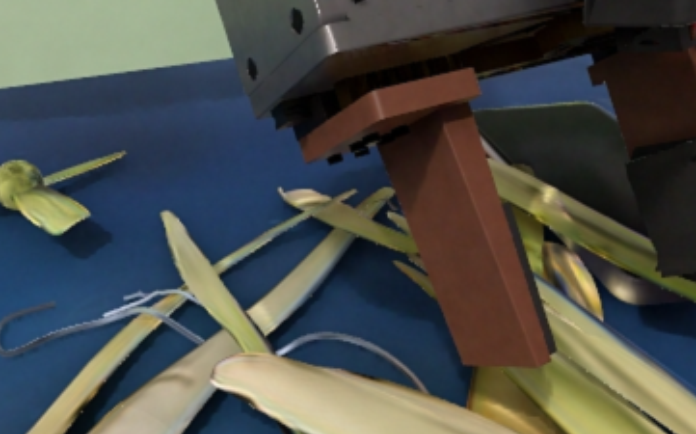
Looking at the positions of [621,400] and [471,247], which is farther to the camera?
[621,400]

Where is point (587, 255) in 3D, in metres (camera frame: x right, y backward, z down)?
(0.089, -0.280, 0.015)

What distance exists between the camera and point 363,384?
0.188 m

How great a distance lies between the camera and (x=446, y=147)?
0.160 meters

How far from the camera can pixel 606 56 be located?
22.4 centimetres

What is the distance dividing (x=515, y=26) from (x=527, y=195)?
13.3cm

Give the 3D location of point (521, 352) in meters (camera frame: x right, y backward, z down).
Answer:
(0.038, -0.162, 0.030)

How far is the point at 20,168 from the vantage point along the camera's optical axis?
301mm

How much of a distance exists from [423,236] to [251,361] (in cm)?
5.8

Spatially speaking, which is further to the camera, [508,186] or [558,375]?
[508,186]

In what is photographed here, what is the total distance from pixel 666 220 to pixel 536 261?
5.9 cm

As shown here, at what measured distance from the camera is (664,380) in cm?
19.3

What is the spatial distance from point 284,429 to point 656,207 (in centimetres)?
12.3

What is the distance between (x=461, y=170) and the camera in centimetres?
15.9

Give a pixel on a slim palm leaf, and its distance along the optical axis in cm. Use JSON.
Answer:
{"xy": [226, 311], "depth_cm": 23.6}

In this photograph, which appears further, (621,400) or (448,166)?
(621,400)

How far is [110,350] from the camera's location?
22.2cm

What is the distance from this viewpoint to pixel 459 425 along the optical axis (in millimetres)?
183
